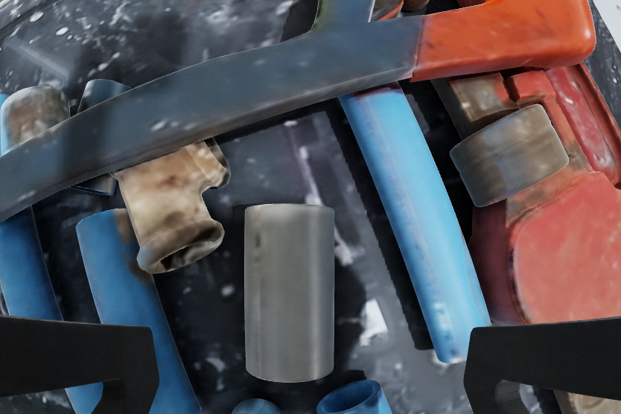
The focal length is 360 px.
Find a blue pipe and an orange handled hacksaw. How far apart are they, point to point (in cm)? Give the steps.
Blue pipe: pixel (400, 141), depth ~ 9.9 cm
Orange handled hacksaw: pixel (509, 28), depth ~ 8.6 cm
Gap across the image ~ 5.1 cm
Depth gap = 9.9 - 8.6 = 1.3 cm
Straight-line distance = sqrt(gap across the image**2 + depth gap**2) = sqrt(5.1**2 + 1.3**2) = 5.3 cm
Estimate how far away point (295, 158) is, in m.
0.12
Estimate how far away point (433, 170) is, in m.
0.10
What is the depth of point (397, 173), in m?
0.10
